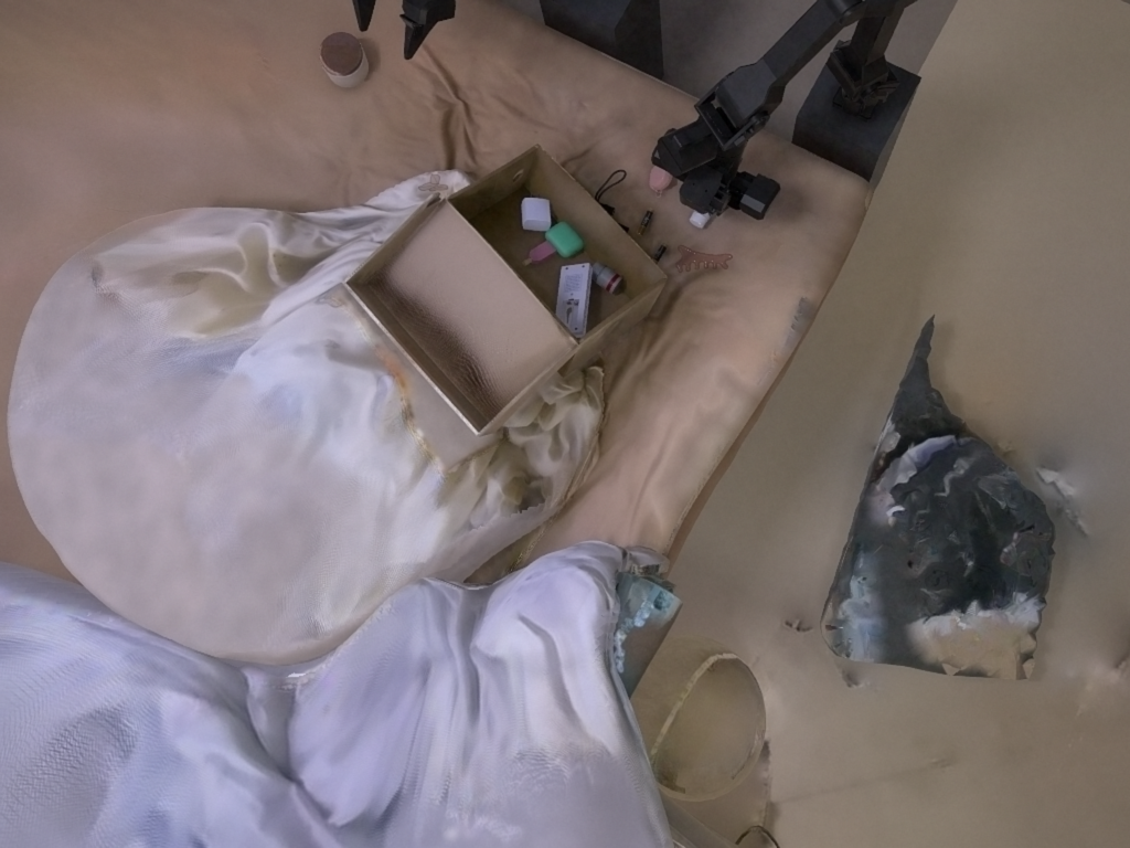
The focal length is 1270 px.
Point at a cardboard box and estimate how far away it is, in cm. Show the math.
Position in the image: (486, 354)
Opposite edges: (413, 366), (597, 202)
Size in pixels = sqrt((597 - 413)**2 + (366 - 202)**2) = 246 px
True size ~ 37.3 cm
Distance from the camera = focal length * true size / size in pixels = 1270 * 37.3 / 246 = 192.6 cm
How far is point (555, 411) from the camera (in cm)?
183.1
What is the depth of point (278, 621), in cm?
172.3
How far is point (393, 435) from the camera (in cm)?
176.0
